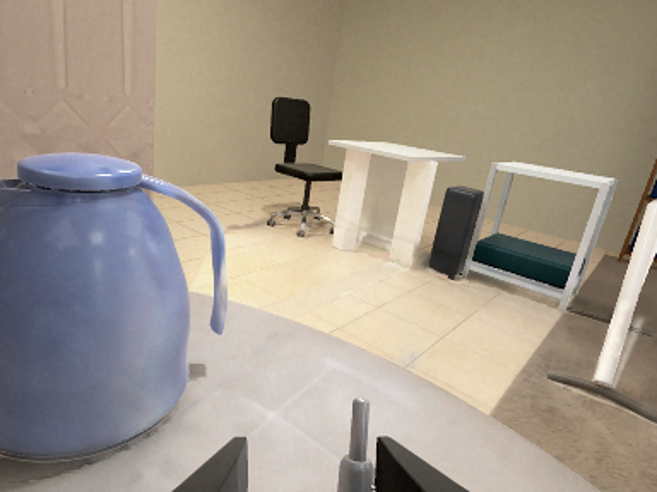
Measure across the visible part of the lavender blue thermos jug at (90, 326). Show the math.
True span ≈ 15.8 cm
Edges: (86, 189), (95, 455)
Span in the image = √((95 - 86)² + (455 - 189)²) = 266 px
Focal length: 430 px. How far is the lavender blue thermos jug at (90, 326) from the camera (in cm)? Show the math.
Depth = focal length · true span / span in the image = 430 · 15.8 / 266 = 25.5 cm
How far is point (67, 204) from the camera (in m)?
0.239
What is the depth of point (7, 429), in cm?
24.5
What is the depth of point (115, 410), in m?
0.259
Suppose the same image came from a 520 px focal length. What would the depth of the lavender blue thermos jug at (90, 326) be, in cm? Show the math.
Depth = focal length · true span / span in the image = 520 · 15.8 / 266 = 30.9 cm
